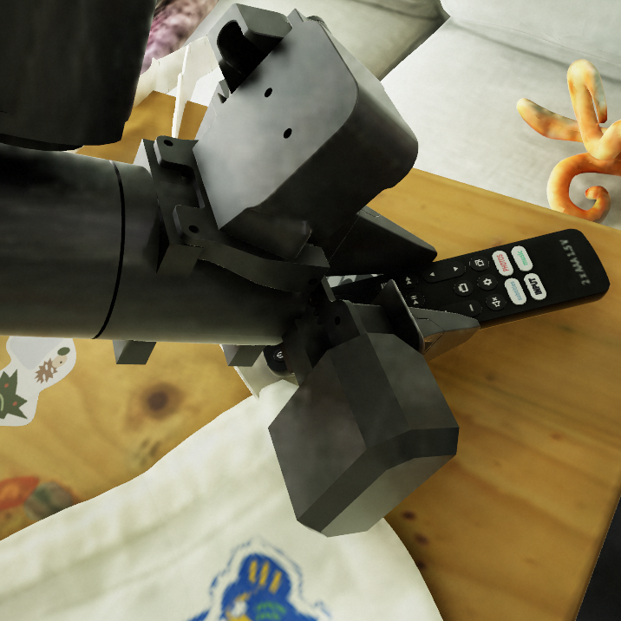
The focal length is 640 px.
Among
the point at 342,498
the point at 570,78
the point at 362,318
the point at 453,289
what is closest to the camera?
the point at 342,498

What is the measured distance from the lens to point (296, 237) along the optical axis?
18.9 centimetres

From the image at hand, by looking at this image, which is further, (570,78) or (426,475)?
(570,78)

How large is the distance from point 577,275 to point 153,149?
0.186 meters

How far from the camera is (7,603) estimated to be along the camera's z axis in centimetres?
27.3

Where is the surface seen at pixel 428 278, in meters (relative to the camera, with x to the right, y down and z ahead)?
(0.054, -0.014, 0.291)

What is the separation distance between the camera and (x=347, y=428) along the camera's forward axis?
18.0cm

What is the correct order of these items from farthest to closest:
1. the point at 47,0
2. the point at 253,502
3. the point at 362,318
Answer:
1. the point at 253,502
2. the point at 362,318
3. the point at 47,0

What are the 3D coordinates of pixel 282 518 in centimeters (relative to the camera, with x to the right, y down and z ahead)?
(-1.1, 8.3, 25.6)

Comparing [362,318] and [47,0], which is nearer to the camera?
[47,0]

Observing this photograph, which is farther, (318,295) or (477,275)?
(477,275)

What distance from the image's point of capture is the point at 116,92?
161mm

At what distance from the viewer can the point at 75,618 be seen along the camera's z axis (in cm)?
26.6

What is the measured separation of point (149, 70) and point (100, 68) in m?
0.293

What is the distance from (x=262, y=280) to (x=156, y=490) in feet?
0.434

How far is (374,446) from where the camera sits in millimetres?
172

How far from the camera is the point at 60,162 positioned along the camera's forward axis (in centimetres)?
18.2

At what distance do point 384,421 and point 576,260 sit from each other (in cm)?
15.6

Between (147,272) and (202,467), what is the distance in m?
0.117

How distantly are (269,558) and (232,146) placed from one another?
0.526ft

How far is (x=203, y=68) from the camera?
46.5 centimetres

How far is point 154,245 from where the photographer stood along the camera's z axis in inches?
7.35

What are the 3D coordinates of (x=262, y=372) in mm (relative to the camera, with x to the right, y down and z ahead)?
(-21, 28, 285)
